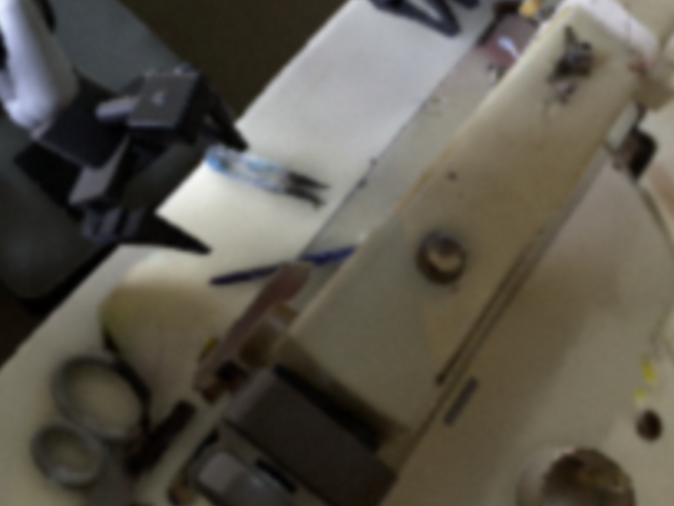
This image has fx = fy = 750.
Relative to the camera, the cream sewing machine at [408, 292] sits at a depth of 42 cm.
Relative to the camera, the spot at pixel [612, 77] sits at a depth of 49 cm.
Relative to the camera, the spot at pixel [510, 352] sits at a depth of 66 cm.
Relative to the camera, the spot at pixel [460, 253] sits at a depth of 42 cm.
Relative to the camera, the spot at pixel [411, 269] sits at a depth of 43 cm.
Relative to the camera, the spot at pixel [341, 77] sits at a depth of 71 cm.
